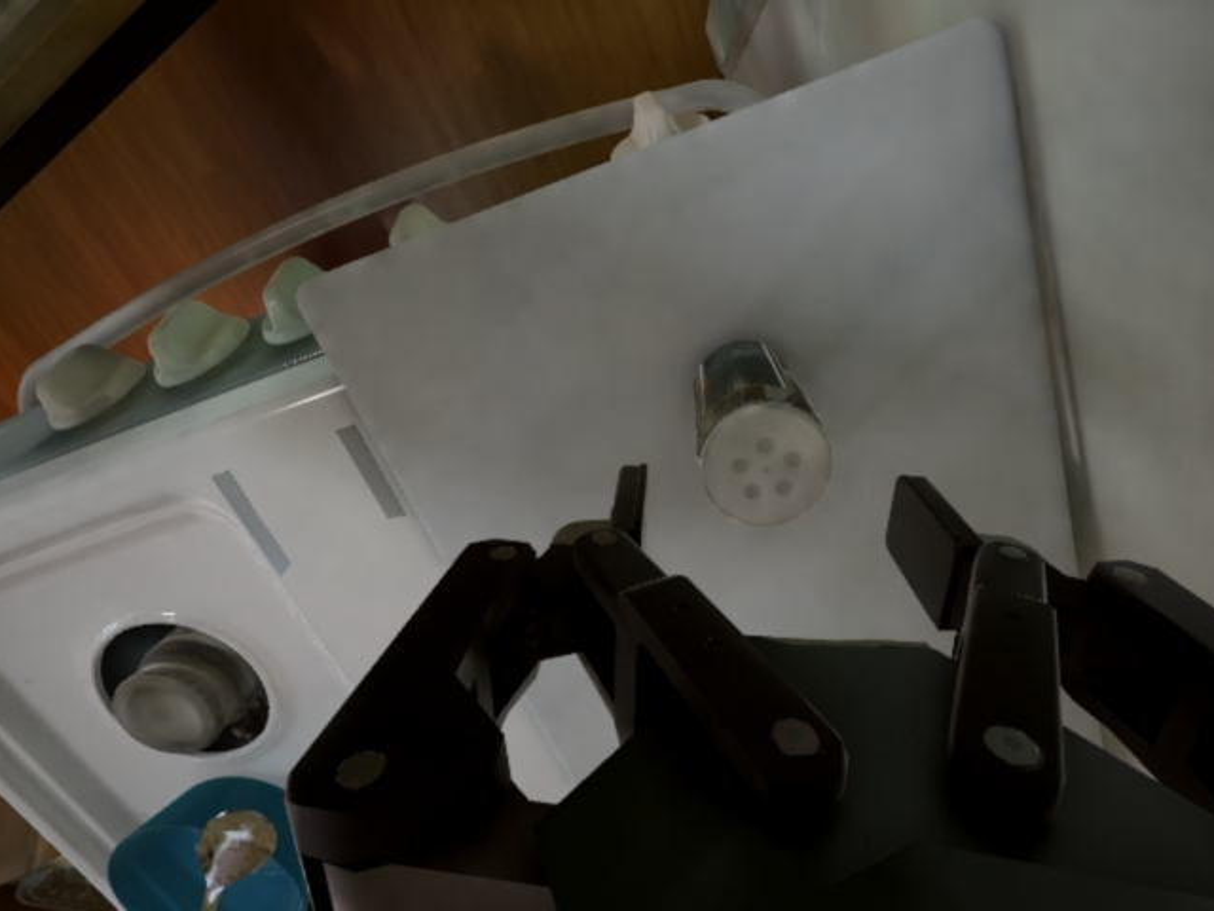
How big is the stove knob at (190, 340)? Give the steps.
Real span ≈ 4.8 cm
Opposite edges: (155, 376), (219, 312)
Span in pixels = √((219 − 155)² + (376 − 312)²) = 91 px
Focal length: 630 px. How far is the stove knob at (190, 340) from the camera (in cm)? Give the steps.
Distance = focal length × real span ÷ span in pixels = 630 × 4.8 ÷ 91 = 33.2 cm
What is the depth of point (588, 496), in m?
0.292
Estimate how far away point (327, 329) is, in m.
0.264
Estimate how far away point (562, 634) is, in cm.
11.9
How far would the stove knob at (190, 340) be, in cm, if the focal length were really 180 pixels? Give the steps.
Distance = focal length × real span ÷ span in pixels = 180 × 4.8 ÷ 91 = 9.5 cm
